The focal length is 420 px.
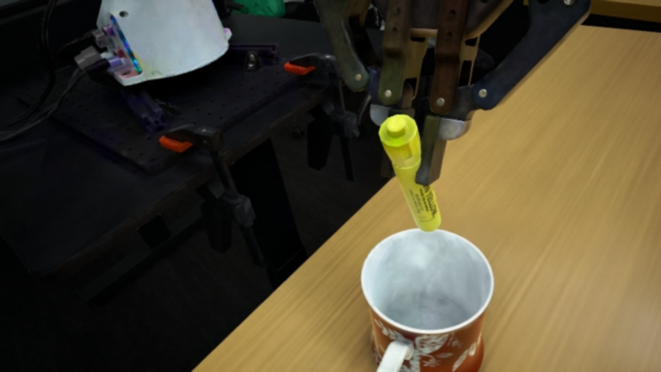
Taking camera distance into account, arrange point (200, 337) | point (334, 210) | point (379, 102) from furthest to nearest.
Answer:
point (334, 210), point (200, 337), point (379, 102)

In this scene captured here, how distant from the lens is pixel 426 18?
19.6 centimetres

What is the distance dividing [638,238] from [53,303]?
1.679 meters

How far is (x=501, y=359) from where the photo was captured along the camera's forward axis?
0.335 metres

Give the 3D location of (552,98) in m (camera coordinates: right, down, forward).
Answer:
(0.331, -0.130, 0.620)

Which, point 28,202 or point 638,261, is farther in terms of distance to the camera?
point 28,202

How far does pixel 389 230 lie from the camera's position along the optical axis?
1.516 ft

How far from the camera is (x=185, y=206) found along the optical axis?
5.783 feet

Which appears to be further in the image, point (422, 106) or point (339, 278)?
point (422, 106)

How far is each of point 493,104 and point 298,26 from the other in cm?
68.7

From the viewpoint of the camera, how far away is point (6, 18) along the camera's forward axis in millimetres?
859

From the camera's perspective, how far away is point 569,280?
381 mm

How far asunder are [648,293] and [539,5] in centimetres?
31.7

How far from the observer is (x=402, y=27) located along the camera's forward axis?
0.197m

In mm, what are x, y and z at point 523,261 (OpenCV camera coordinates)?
(188, 73, 404)

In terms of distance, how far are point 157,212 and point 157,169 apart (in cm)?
5.7

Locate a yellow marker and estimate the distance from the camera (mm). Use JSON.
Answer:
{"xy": [429, 222], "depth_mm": 274}

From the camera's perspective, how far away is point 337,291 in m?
0.409
